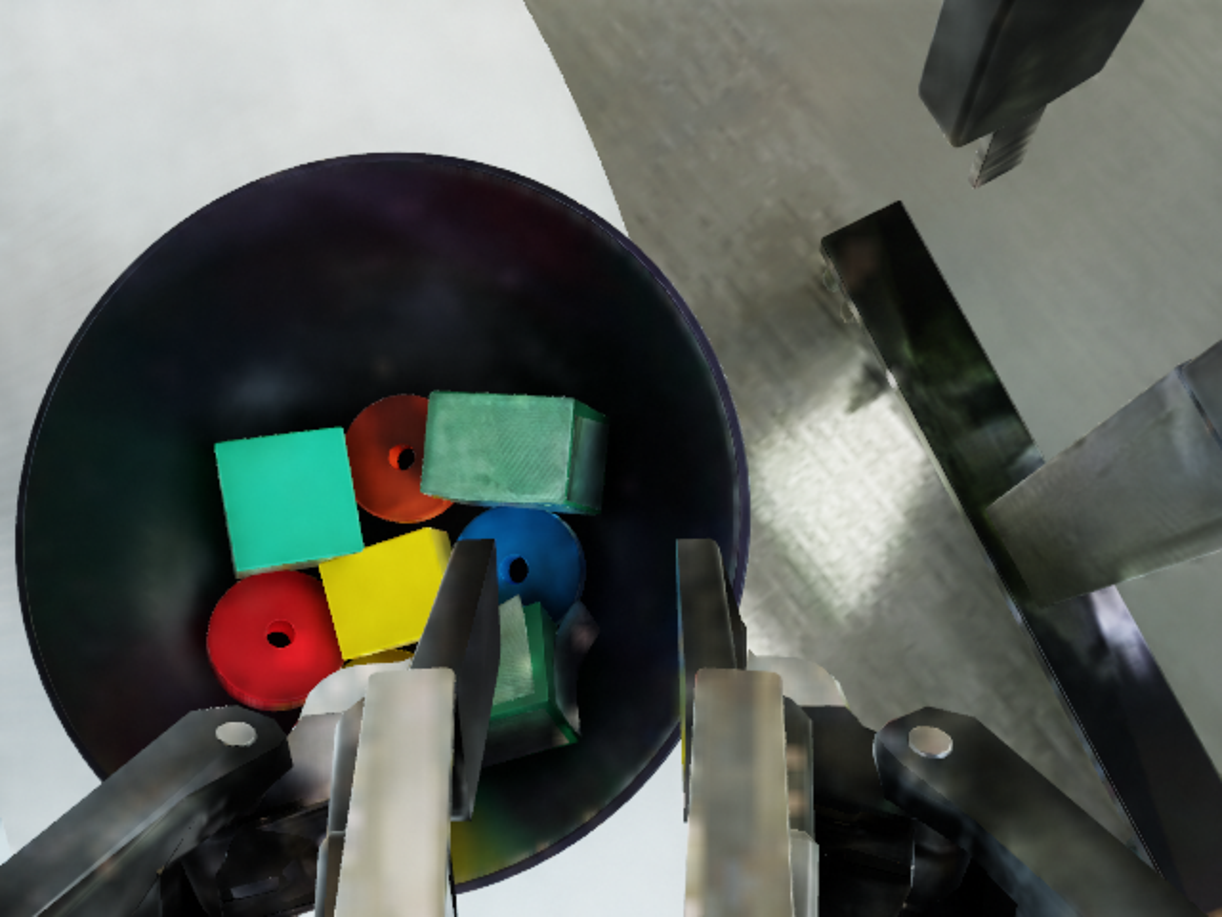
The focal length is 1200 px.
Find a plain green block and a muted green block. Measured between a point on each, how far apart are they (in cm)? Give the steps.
Plain green block: pixel (306, 495), depth ~ 31.1 cm
Muted green block: pixel (569, 436), depth ~ 29.1 cm
Offset in the image plane ~ 7.0 cm
Depth offset = 31.1 - 29.1 = 2.0 cm
Straight-line distance = sqrt(offset in the image plane**2 + depth offset**2) = sqrt(7.0**2 + 2.0**2) = 7.3 cm
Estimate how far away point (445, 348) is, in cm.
33.4
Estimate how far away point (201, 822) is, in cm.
12.3
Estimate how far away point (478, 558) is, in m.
0.171
